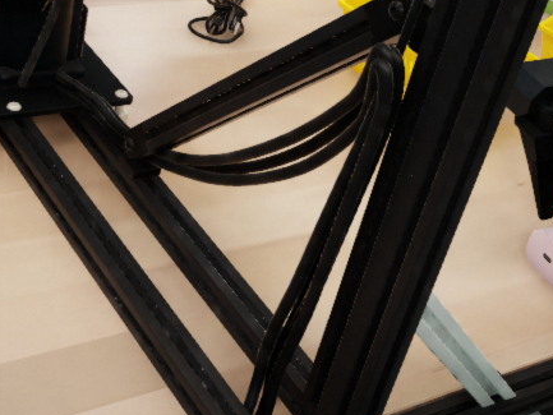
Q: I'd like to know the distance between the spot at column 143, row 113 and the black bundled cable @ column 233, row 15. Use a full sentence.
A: The vector from the spot at column 143, row 113 to the black bundled cable @ column 233, row 15 has a length of 171 millimeters.
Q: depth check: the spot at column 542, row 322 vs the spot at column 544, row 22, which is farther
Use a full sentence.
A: As for the spot at column 542, row 322 and the spot at column 544, row 22, the farther away is the spot at column 544, row 22.
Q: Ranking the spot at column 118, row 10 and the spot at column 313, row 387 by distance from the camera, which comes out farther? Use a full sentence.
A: Looking at the spot at column 118, row 10 and the spot at column 313, row 387, the one further back is the spot at column 118, row 10.
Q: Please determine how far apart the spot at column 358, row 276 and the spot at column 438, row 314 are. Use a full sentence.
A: The real-world distance between the spot at column 358, row 276 and the spot at column 438, row 314 is approximately 49 millimeters.
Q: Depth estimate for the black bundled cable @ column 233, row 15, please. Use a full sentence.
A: The camera is separated from the black bundled cable @ column 233, row 15 by 938 millimeters.
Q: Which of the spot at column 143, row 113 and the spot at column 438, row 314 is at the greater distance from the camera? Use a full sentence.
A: Between the spot at column 438, row 314 and the spot at column 143, row 113, the one that lies farther from the camera is the spot at column 143, row 113.
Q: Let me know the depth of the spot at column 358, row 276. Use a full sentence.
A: Along the camera's viewing axis, the spot at column 358, row 276 is 530 millimeters out.
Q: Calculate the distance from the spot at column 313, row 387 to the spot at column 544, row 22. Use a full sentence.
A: The distance separating the spot at column 313, row 387 and the spot at column 544, row 22 is roughly 537 millimeters.
